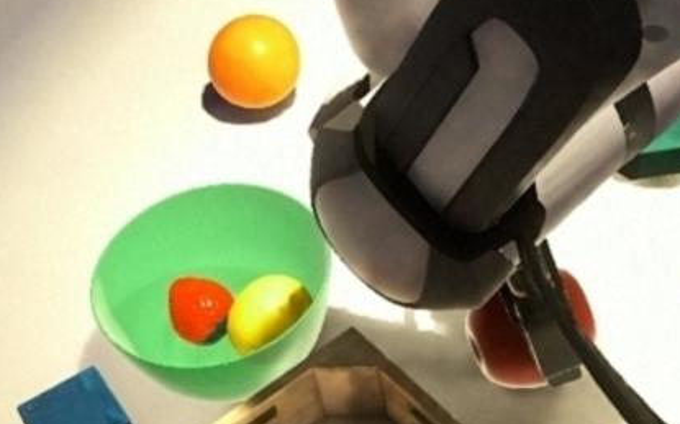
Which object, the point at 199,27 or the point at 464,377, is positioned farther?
the point at 199,27

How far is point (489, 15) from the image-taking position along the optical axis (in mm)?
438

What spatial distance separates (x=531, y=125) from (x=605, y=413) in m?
0.452

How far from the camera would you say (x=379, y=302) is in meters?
0.960

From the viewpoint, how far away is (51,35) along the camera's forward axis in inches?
47.95

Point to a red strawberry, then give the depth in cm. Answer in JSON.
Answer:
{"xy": [205, 320], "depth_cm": 92.3}

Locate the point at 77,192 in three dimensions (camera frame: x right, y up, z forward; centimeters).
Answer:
(-19.7, 1.5, 107.8)

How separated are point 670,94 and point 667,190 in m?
0.402

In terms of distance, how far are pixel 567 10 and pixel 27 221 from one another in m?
0.717

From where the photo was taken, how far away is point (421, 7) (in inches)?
25.07

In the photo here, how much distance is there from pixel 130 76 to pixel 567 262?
1.340 ft

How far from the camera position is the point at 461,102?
47.9cm

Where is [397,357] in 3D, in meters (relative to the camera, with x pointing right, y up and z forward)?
(0.037, -0.094, 0.925)

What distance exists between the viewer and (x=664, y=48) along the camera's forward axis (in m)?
0.426

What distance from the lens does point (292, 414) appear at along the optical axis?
876 mm

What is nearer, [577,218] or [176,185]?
[577,218]

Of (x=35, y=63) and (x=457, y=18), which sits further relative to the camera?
(x=35, y=63)

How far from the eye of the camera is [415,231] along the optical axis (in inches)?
21.83

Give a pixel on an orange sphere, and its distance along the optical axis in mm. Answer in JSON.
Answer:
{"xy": [267, 69], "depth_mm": 1064}
